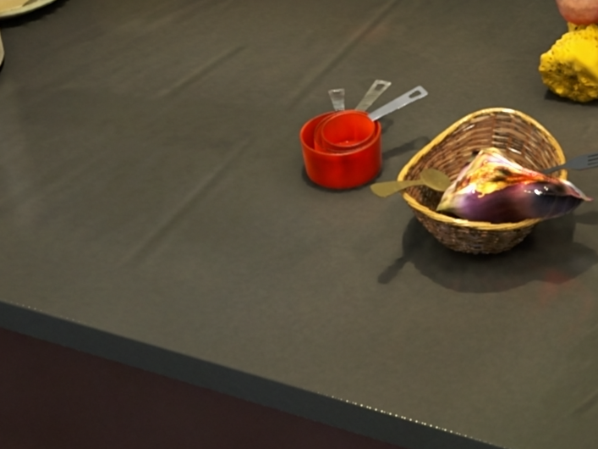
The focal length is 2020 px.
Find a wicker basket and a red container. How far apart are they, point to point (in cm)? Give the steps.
Wicker basket: at (449, 147), depth ~ 219.5 cm
Red container: at (355, 167), depth ~ 221.6 cm
Difference across the image ~ 10.4 cm
Depth difference = 221.6 - 219.5 = 2.1 cm
Total distance = sqrt(difference across the image**2 + depth difference**2) = sqrt(10.4**2 + 2.1**2) = 10.6 cm
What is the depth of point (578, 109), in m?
2.326
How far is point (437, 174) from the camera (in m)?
2.167
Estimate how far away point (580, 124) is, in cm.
230.0
